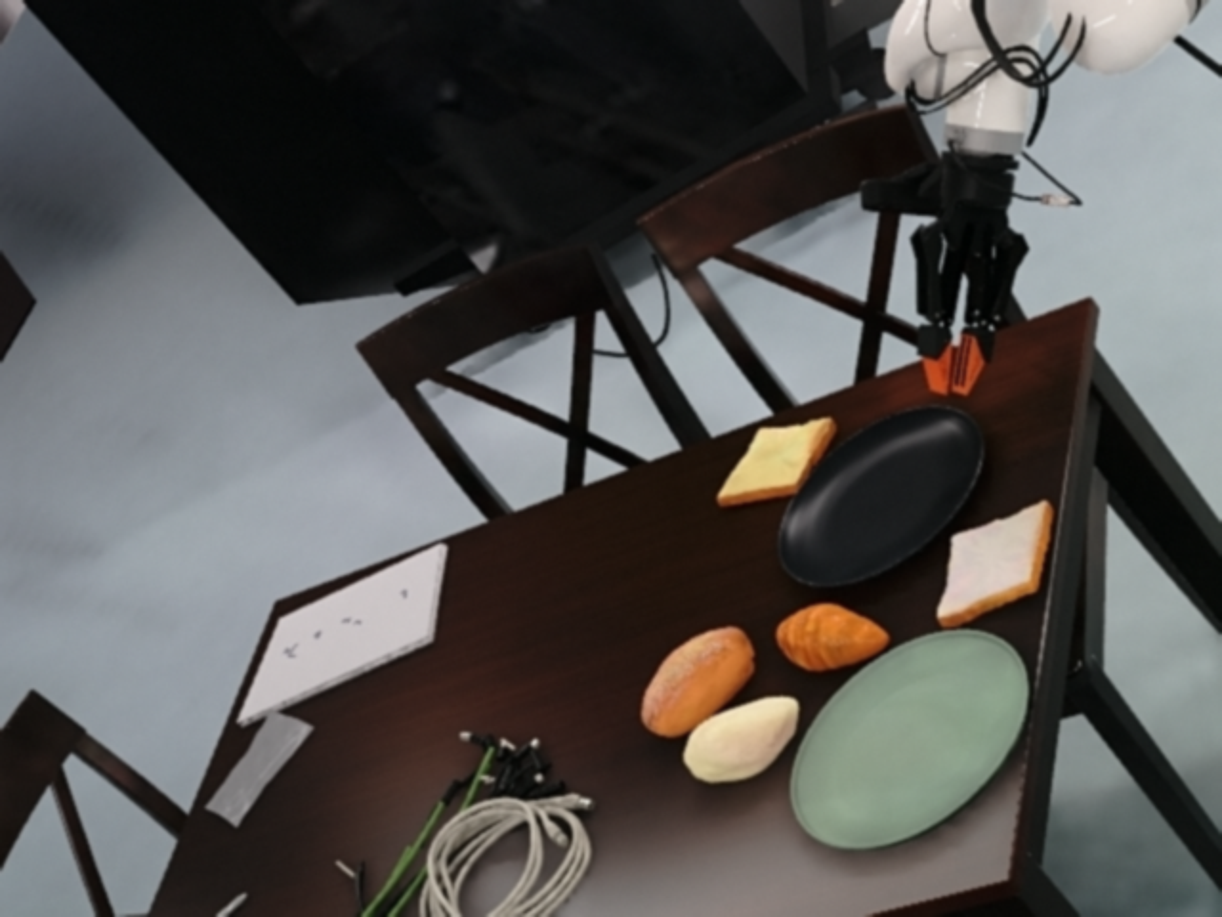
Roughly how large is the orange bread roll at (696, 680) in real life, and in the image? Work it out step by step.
True size ≈ 14.0 cm
Edges: (649, 728), (744, 633)
Size in the image = √((744 − 649)² + (728 − 633)²) = 134 px
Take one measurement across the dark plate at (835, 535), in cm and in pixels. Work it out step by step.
True size ≈ 25.5 cm
Edges: (786, 572), (975, 421)
Size in the image = √((975 − 786)² + (572 − 421)²) = 242 px
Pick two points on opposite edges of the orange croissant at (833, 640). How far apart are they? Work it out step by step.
True size ≈ 6.7 cm
Edges: (824, 603), (840, 666)
Size in the image = √((840 − 824)² + (666 − 603)²) = 65 px
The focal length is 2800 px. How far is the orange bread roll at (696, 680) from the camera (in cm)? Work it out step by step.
Distance = focal length × true size ÷ size in the image = 2800 × 14.0 ÷ 134 = 292.5 cm
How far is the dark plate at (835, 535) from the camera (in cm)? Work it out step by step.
Distance = focal length × true size ÷ size in the image = 2800 × 25.5 ÷ 242 = 295.0 cm
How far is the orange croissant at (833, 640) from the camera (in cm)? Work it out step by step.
Distance = focal length × true size ÷ size in the image = 2800 × 6.7 ÷ 65 = 288.6 cm
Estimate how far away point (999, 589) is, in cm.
273.2
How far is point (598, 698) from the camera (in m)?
3.056
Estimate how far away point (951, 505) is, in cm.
289.9
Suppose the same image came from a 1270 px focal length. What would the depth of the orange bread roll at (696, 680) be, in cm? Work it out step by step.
Distance = focal length × true size ÷ size in the image = 1270 × 14.0 ÷ 134 = 132.7 cm
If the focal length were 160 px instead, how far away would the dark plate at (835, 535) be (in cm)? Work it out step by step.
Distance = focal length × true size ÷ size in the image = 160 × 25.5 ÷ 242 = 16.9 cm
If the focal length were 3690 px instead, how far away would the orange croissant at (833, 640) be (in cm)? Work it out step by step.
Distance = focal length × true size ÷ size in the image = 3690 × 6.7 ÷ 65 = 380.4 cm
